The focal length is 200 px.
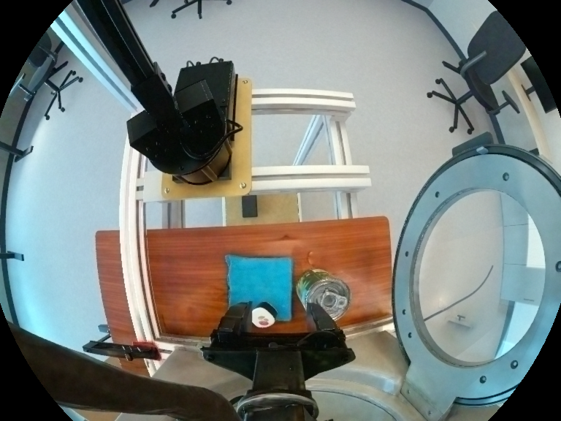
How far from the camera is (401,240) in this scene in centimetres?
24.2

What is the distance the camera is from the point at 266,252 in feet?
1.084

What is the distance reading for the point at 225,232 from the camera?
32.9cm

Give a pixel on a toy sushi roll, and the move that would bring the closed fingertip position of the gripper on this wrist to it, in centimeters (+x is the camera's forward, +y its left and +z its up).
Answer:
[260, 314], offset (11.0, 3.0, -6.4)

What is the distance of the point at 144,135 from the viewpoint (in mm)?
147

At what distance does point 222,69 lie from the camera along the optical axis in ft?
0.809

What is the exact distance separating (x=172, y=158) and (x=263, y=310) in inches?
9.55

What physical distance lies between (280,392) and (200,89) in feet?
0.732

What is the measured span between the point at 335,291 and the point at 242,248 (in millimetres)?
162

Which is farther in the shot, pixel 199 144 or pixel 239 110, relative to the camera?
pixel 239 110

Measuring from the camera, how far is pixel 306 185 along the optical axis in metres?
0.308

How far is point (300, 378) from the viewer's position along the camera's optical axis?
0.081 meters

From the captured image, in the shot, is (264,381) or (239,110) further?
(239,110)

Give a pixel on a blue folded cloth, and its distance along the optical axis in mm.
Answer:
(272,275), 320 mm

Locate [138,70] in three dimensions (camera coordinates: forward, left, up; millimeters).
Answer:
(99, 105, 104)

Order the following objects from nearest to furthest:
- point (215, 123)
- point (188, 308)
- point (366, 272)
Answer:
point (215, 123) < point (188, 308) < point (366, 272)

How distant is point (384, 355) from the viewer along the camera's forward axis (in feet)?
0.702

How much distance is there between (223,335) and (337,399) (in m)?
0.229

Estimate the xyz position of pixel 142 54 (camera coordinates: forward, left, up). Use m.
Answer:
(0.087, 0.094, 0.106)
